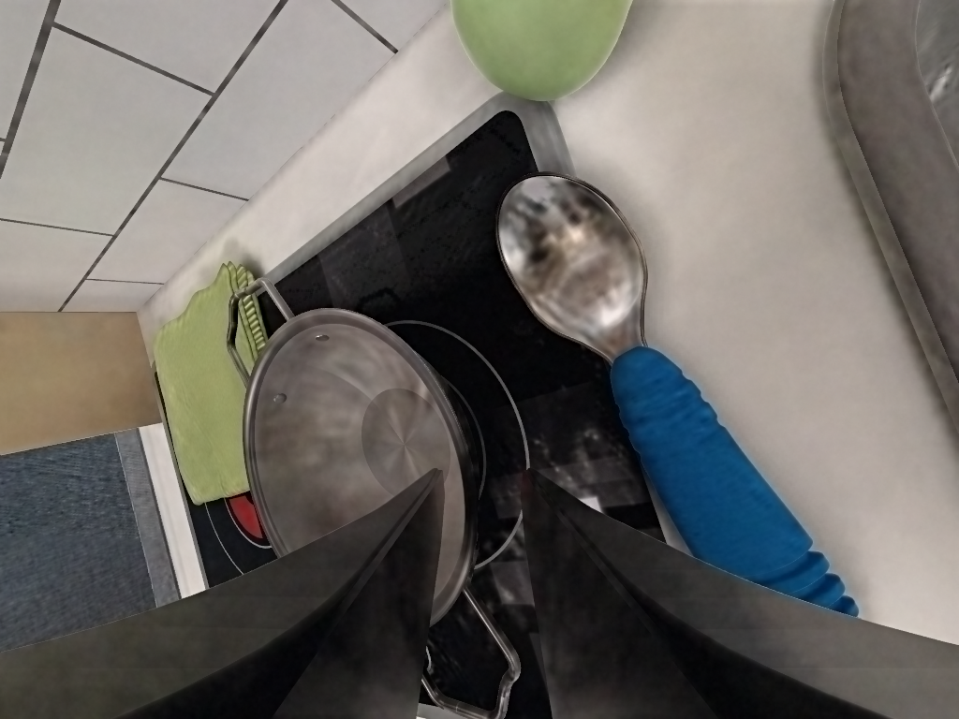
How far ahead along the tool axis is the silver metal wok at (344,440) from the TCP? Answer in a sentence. In the gripper's forward direction, the gap from the tips to the silver metal wok measures 3.7 cm.
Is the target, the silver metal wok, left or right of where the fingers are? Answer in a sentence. From the hand's current position, the silver metal wok is to the left.
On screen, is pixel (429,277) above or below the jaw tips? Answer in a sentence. In the photo, pixel (429,277) is above the jaw tips.
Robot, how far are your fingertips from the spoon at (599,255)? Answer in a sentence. Measured at the fingertips, my distance to the spoon is 6.5 cm.
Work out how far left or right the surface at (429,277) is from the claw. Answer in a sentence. With respect to the gripper tips, the lateral displacement of the surface at (429,277) is 1.7 cm left.
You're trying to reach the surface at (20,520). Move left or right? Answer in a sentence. To bring the tool in line with the surface at (20,520), nudge it left.
